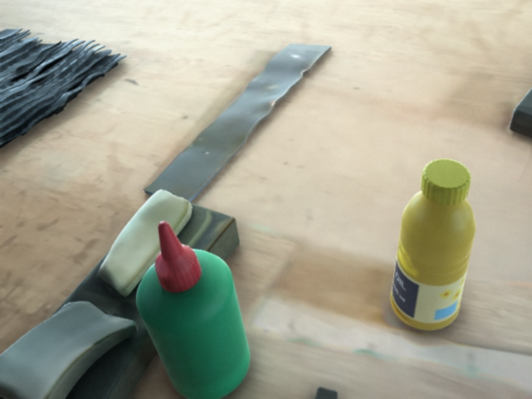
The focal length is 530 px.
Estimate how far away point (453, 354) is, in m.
0.336
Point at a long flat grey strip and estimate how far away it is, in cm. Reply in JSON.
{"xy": [207, 162], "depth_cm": 47.3}
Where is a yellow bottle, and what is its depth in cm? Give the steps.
Position in the image: (428, 273)
Edge pixels: (396, 256), (467, 268)
Apparent size = sqrt((467 - 396)^2 + (268 - 256)^2) = 72 px
Actual size ≈ 4.2 cm
Depth = focal length * actual size / apparent size = 530 * 4.2 / 72 = 30.9 cm
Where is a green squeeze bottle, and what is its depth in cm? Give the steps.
Position in the image: (185, 322)
Edge pixels: (153, 343), (240, 311)
Apparent size = sqrt((240 - 153)^2 + (343 - 311)^2) = 93 px
Actual size ≈ 4.8 cm
Depth = focal length * actual size / apparent size = 530 * 4.8 / 93 = 27.4 cm
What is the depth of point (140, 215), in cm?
38.0
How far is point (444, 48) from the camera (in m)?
0.612
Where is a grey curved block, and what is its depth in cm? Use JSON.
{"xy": [28, 365], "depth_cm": 29.8}
